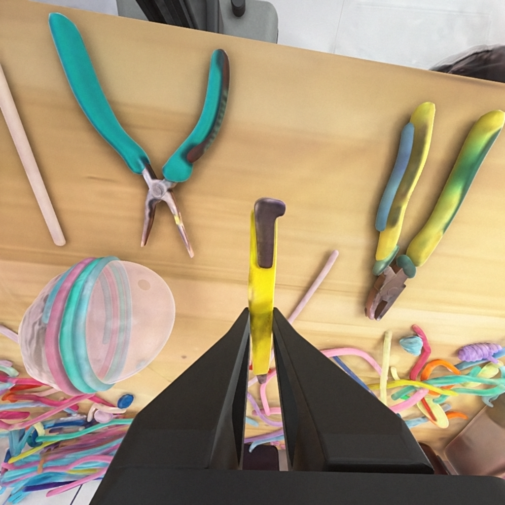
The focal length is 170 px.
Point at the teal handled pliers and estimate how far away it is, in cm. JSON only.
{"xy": [90, 95], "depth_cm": 11.9}
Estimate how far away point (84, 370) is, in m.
0.107
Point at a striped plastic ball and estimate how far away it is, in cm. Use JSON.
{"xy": [93, 325], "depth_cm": 11.1}
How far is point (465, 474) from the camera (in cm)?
30.8
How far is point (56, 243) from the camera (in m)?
0.171
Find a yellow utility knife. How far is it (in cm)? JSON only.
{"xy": [259, 277], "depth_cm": 9.0}
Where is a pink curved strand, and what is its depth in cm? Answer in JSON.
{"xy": [345, 352], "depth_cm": 23.0}
